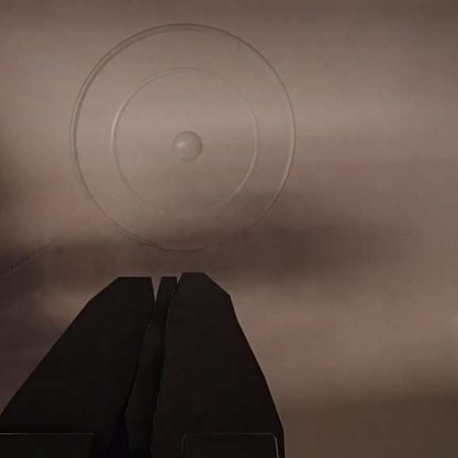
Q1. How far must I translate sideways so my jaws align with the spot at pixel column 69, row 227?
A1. Estimate: 30 millimeters left.

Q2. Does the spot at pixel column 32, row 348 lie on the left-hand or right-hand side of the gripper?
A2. The answer is left.

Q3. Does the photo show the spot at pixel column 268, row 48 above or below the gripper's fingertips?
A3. The spot at pixel column 268, row 48 appears above the gripper's fingertips in the photo.

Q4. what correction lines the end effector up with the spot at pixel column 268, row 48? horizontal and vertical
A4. Roughly 23 millimeters right and 38 millimeters up.

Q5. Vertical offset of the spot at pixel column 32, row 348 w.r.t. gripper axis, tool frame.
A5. 40 millimeters down relative to the gripper axis.

